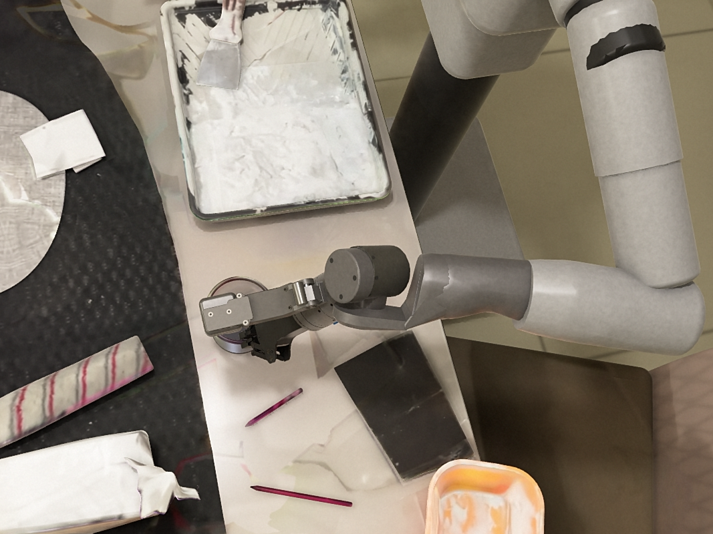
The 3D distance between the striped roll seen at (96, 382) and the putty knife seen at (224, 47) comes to 0.548 m.
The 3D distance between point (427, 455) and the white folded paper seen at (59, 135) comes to 0.712 m.
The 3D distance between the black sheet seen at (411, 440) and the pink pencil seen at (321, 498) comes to 0.149 m.
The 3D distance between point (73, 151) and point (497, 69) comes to 0.629 m.
